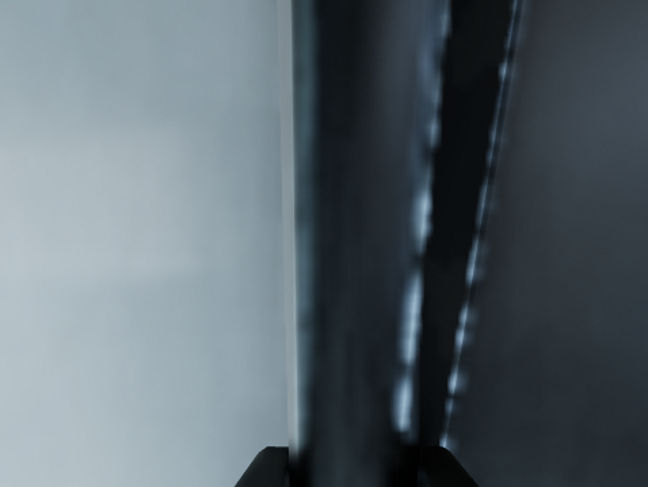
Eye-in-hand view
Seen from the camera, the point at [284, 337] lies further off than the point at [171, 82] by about 3.4 cm.
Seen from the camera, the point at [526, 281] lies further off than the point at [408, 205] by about 3.1 cm.
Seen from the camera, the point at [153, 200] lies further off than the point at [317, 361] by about 5.5 cm.
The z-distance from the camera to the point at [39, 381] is 17.0 cm.
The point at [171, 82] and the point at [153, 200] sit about 2.1 cm from each other.
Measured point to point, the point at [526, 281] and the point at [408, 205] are 3.5 cm apart.
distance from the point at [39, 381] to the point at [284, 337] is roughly 4.4 cm
